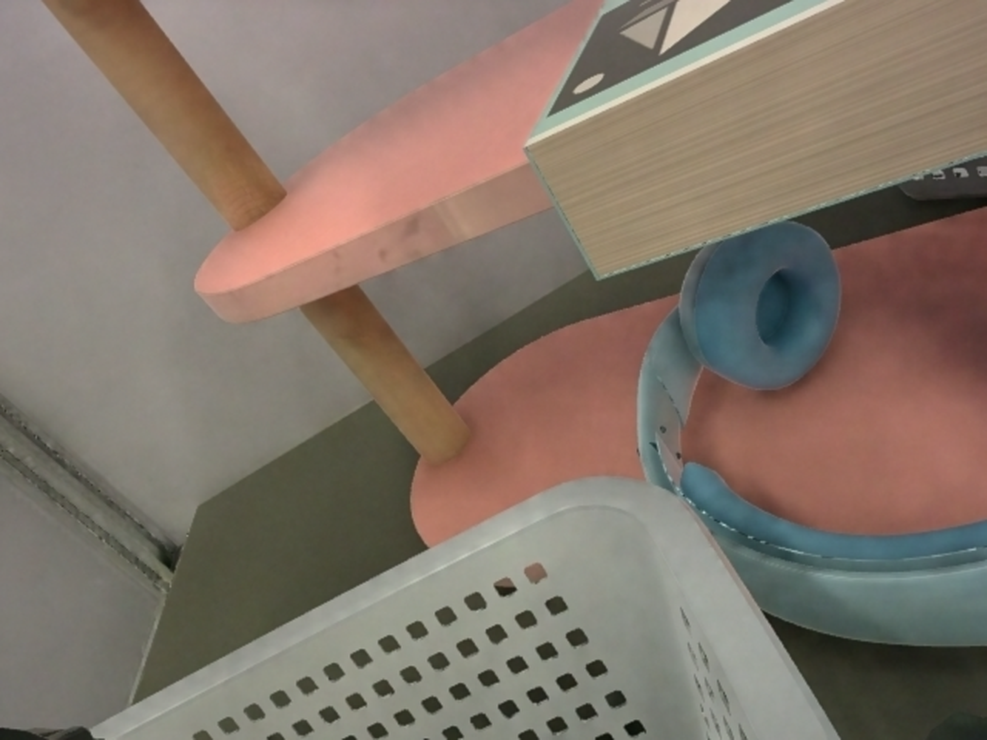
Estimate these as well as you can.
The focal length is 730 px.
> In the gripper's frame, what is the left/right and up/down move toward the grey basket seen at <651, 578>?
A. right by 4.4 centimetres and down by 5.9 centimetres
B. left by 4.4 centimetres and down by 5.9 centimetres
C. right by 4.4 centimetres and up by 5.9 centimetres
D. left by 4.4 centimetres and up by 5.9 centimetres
A
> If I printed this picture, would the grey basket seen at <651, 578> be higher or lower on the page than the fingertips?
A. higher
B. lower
A
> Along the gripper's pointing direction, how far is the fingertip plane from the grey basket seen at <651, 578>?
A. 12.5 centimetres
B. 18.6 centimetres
A
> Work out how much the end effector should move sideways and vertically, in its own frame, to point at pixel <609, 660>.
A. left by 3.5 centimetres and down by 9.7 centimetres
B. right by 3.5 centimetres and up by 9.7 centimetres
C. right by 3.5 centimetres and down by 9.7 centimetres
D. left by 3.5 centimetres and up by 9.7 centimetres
C
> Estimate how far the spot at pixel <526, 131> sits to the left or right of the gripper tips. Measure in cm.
Right by 0.7 centimetres.
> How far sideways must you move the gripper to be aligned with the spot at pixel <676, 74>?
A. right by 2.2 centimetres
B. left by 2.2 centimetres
A
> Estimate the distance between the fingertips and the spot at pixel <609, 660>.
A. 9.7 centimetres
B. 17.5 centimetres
B
